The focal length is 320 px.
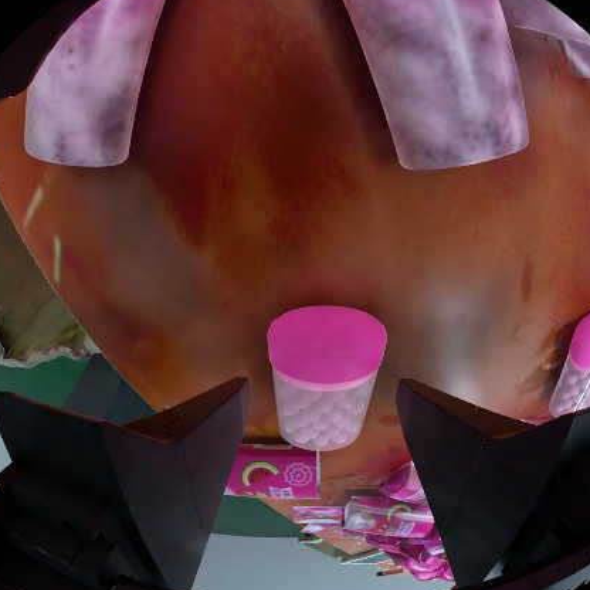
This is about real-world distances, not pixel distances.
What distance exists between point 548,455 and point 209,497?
0.07 meters

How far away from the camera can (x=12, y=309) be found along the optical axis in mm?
345

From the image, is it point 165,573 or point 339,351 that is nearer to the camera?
point 165,573

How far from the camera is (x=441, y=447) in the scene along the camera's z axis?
7.0 cm

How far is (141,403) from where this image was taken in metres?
0.25

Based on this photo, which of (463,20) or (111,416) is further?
(111,416)

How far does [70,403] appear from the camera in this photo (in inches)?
10.86

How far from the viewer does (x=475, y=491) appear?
0.05 meters

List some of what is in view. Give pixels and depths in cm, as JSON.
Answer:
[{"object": "pink packaging", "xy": [407, 525], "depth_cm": 18.3}, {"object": "clear candy tube", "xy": [315, 397], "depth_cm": 9.9}]

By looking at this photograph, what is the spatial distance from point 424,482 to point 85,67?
0.445 feet

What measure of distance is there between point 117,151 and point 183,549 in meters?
0.09

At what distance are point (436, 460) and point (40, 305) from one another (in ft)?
1.82

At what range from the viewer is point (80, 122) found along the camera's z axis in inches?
2.10

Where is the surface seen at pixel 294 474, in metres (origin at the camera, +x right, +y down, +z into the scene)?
(-0.001, 0.087, 0.138)

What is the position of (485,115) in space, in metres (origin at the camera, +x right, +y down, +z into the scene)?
(0.039, -0.036, 0.049)

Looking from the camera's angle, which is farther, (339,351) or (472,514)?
(339,351)

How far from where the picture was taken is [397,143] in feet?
0.21

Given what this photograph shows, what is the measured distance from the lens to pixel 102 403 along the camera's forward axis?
0.749ft
